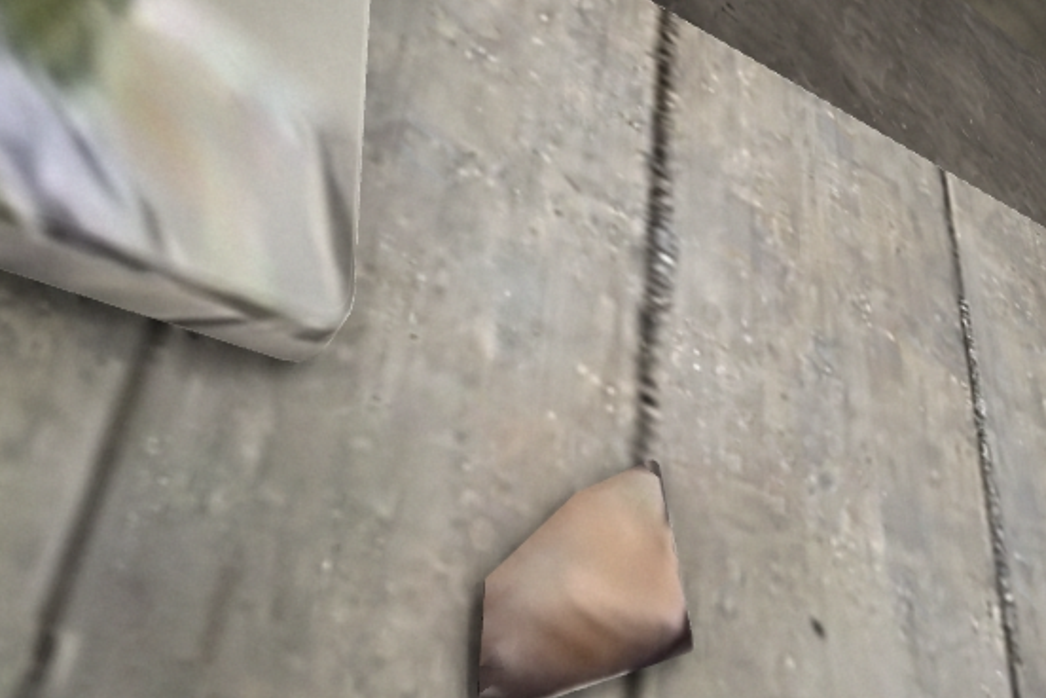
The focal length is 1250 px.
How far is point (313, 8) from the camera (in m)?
0.346
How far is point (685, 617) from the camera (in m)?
0.333
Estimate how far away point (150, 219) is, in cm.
28.3
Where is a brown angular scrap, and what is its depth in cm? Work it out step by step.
Position in the image: (618, 552)
Edge pixels: (545, 521), (599, 682)
Apparent span = √((599 - 545)² + (682 - 521)²) = 170 px
Physical span ≈ 4.4 cm
Distance from the camera = focal length × physical span / apparent span = 1250 × 4.4 / 170 = 32.4 cm
